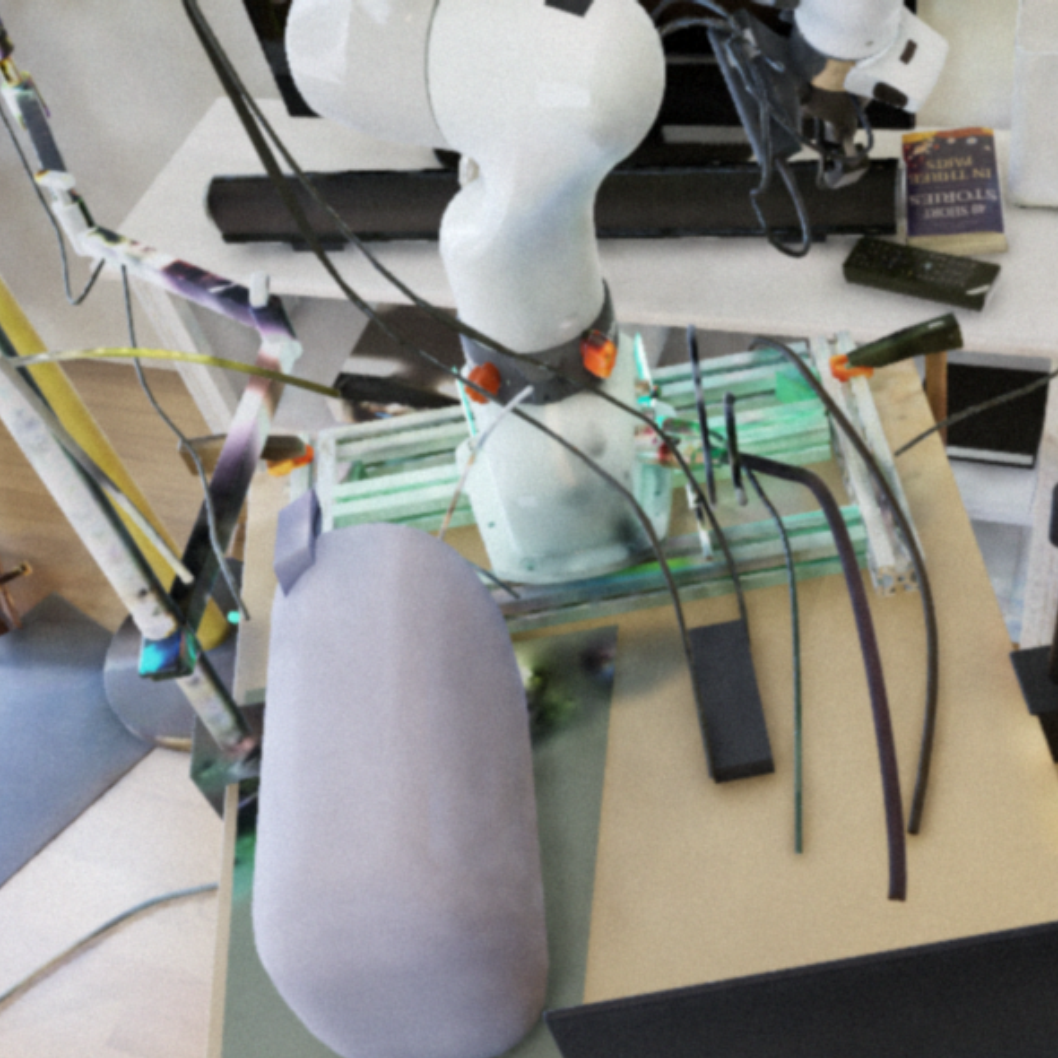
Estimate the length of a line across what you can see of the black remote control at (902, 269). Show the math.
True size: about 16.4 cm
Endpoints: (846, 257), (995, 289)
Apparent size = sqrt((995 - 846)^2 + (289 - 257)^2) = 152 px
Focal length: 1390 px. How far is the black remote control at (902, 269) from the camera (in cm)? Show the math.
Depth = focal length * true size / apparent size = 1390 * 16.4 / 152 = 150.0 cm
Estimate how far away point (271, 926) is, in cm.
74.8
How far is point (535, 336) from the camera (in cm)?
100.5
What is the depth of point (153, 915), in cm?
189.1
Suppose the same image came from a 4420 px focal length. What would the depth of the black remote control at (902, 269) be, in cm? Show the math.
Depth = focal length * true size / apparent size = 4420 * 16.4 / 152 = 476.9 cm
